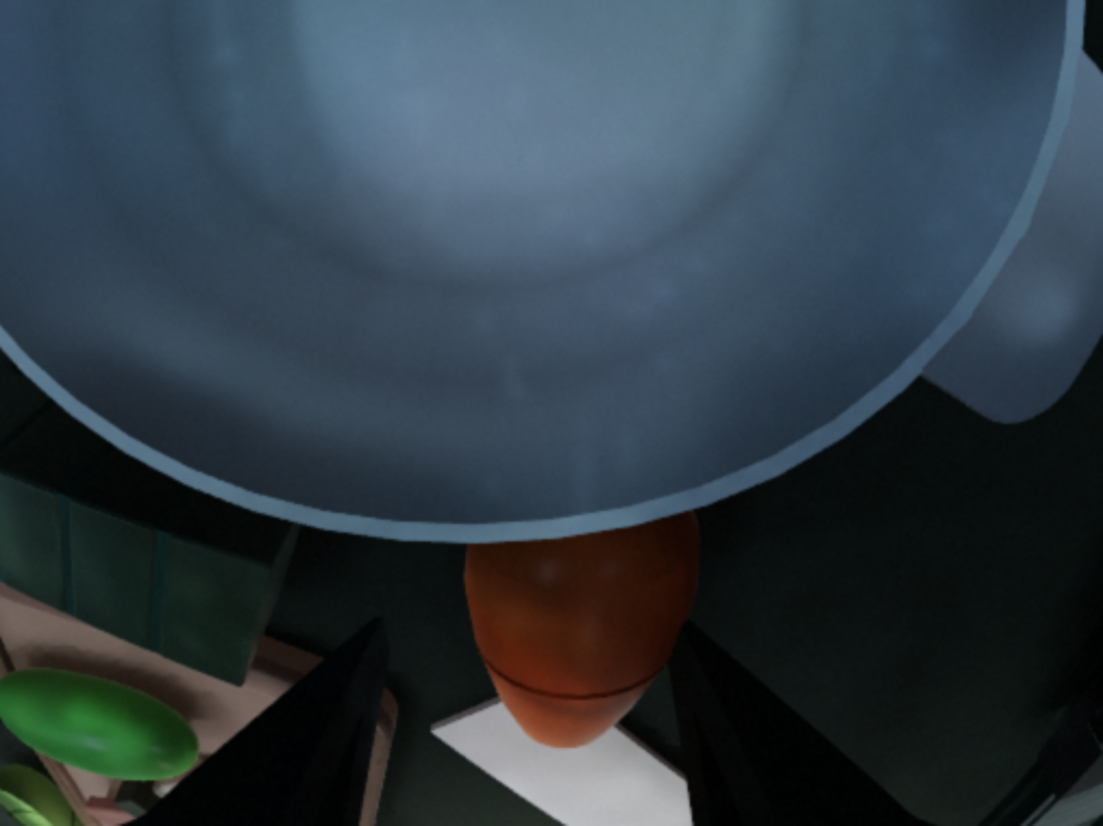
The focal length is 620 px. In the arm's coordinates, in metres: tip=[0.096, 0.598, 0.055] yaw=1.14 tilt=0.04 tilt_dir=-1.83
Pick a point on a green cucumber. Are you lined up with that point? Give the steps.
Green cucumber: at (92, 705)
Where the gripper would land: (532, 568)
Offset right in the picture ≈ -0.125 m
Offset up in the picture ≈ -0.043 m
Picture right, in the arm's axes = (cos(yaw), sin(yaw)) = (cos(1.14), sin(1.14)) = (0.418, 0.909)
Picture up, in the arm's axes = (-sin(yaw), cos(yaw)) = (-0.909, 0.418)
Move = offset right × picture right + offset up × picture up = -0.125 × (0.418, 0.909) + (-0.043) × (-0.909, 0.418) = (-0.013, -0.132) m
Goal = tip + move = (0.096, 0.598) + (-0.013, -0.132) = (0.083, 0.466) m
Length of the move = √((-0.013)² + (-0.132)²) = 0.133 m
Lined up (within 0.02 m)? 0.133 ≥ 0.02, so no
